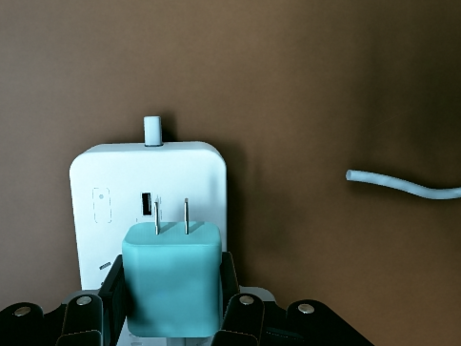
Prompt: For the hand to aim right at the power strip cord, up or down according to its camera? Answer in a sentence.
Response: In the camera picture, the jaws need to travel toward the power strip cord by going up.

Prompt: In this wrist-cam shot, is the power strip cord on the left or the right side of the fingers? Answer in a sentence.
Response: To line up with the power strip cord, the gripper must shift right.

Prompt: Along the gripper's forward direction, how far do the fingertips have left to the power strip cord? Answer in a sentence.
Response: The forward offset of the power strip cord from the gripper's fingertips along the approach axis is 2.3 in.

